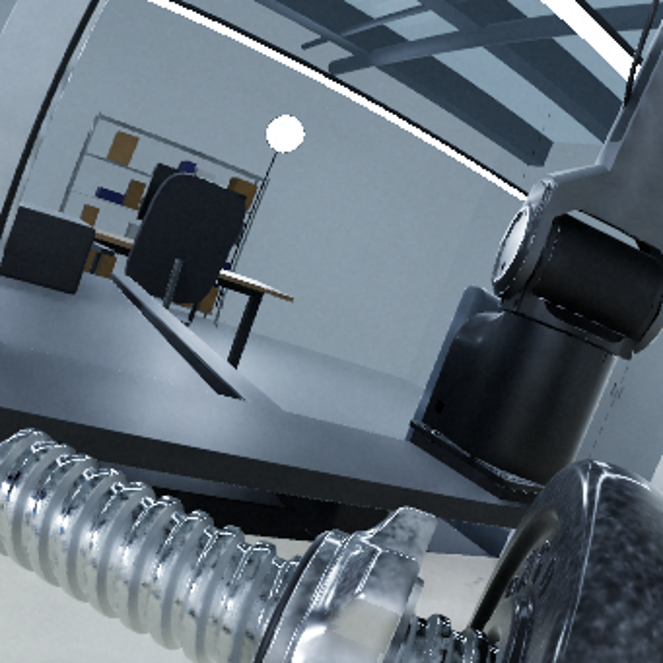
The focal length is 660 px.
Given the silver dumbbell bar at pixel 84,551 and the spot at 6,288, the farther one from the lens is the spot at 6,288.
The distance of the silver dumbbell bar at pixel 84,551 from the spot at 0,107 is about 9 in.
The range from the camera to the spot at 627,156 is 13 in.
The depth of the spot at 588,232 is 13 in.
The distance between the lens and the spot at 578,424 is 13 in.
Out of the spot at 96,551 and the spot at 0,107, the one further from the camera is the spot at 0,107.
